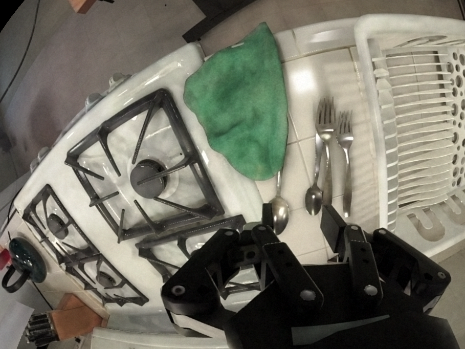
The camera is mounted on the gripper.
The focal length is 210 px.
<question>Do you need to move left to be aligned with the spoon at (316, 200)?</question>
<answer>no</answer>
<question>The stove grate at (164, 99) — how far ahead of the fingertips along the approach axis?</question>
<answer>13 centimetres</answer>
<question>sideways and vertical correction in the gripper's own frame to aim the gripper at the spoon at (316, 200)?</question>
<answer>right by 6 centimetres, down by 5 centimetres</answer>
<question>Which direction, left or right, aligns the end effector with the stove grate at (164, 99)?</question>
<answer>left</answer>
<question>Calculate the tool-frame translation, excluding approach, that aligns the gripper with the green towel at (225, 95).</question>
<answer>left by 7 centimetres, up by 10 centimetres</answer>
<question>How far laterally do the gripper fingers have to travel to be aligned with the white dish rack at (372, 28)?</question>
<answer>right by 7 centimetres</answer>
